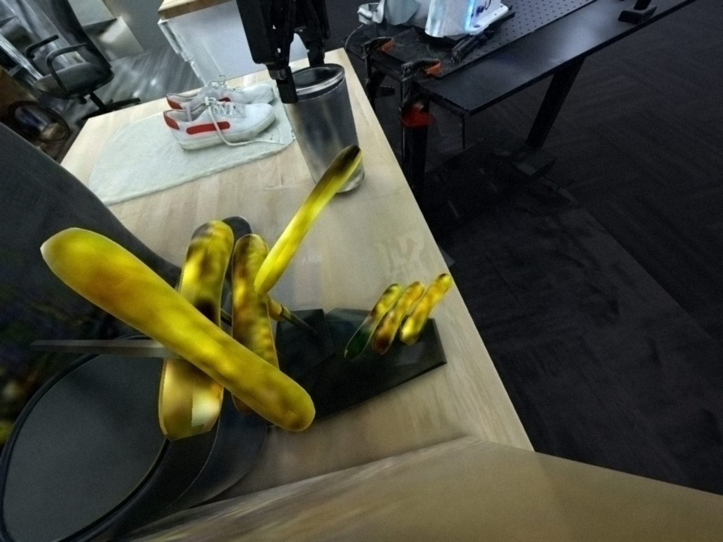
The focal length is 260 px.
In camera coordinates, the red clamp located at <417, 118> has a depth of 30 in.
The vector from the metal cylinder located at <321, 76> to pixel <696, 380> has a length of 61 in.
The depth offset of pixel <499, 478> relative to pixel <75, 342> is -3 in.
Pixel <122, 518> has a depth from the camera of 6 in.
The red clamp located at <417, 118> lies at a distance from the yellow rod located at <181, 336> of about 33 in.
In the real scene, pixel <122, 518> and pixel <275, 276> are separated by 7 in, point to point.
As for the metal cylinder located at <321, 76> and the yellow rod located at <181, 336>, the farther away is the metal cylinder.
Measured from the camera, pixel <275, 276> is 5 in away.
